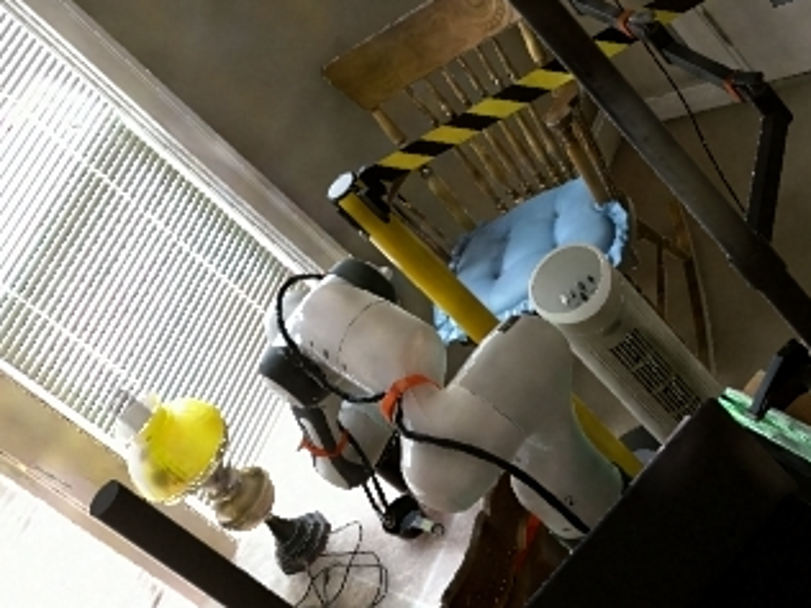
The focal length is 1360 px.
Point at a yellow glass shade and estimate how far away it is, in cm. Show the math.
Position in the image: (170, 434)
Opposite edges: (131, 478), (206, 402)
Apparent size = √((206 - 131)² + (478 - 402)²) = 107 px
Actual size ≈ 18.9 cm
Depth = focal length × actual size / apparent size = 1360 × 18.9 / 107 = 240.2 cm
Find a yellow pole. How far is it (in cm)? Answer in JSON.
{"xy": [342, 193], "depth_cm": 236.3}
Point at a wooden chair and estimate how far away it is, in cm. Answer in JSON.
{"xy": [450, 26], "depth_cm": 300.6}
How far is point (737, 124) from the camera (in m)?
3.48
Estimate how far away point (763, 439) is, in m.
1.48
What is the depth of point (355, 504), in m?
2.60
